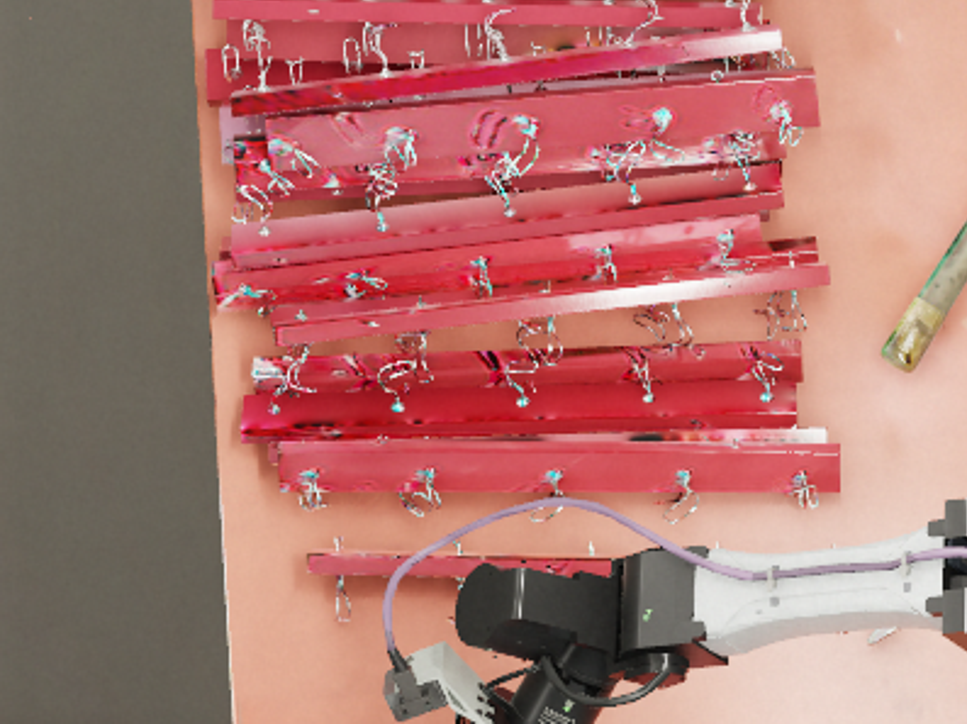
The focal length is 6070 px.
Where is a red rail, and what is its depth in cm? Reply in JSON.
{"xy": [449, 474], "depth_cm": 439.1}
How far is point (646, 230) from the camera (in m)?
4.449
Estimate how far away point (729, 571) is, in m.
3.988
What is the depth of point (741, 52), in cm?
444.2
